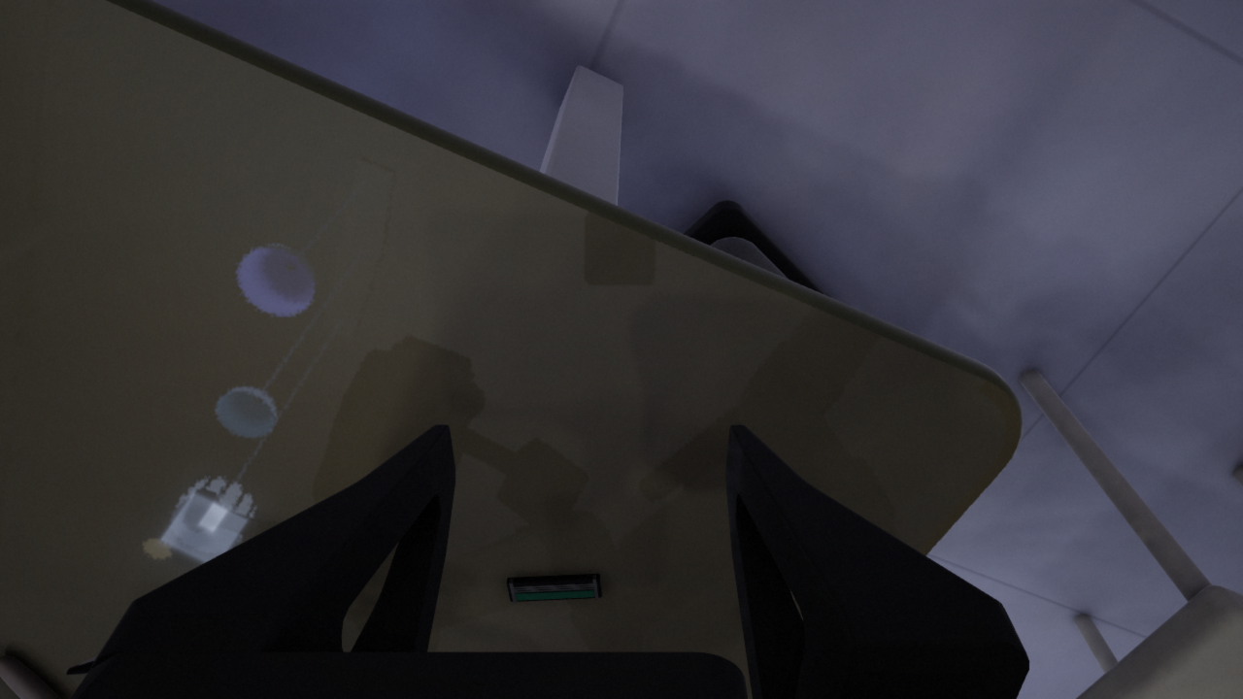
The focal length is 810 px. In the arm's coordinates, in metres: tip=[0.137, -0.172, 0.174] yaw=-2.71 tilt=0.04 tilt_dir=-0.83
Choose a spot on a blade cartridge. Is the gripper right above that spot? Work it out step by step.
Blade cartridge: pixel (537, 587)
Where the gripper would land: (606, 242)
Offset right in the image ≈ -0.031 m
Offset up in the image ≈ -0.153 m
Image right, in the arm's axes = (cos(yaw), sin(yaw)) = (cos(-2.71), sin(-2.71)) = (-0.908, -0.418)
Image up, in the arm's axes = (-sin(yaw), cos(yaw)) = (0.418, -0.908)
Move = offset right * image right + offset up * image up = -0.031 * (-0.908, -0.418) + (-0.153) * (0.418, -0.908) = (-0.036, 0.152) m
Target = tip + move = (0.137, -0.172) + (-0.036, 0.152) = (0.101, -0.020) m
Length of the move = sqrt((-0.036)^2 + 0.152^2) = 0.156 m
Lined up (within 0.02 m)? 0.156 >= 0.02, so no
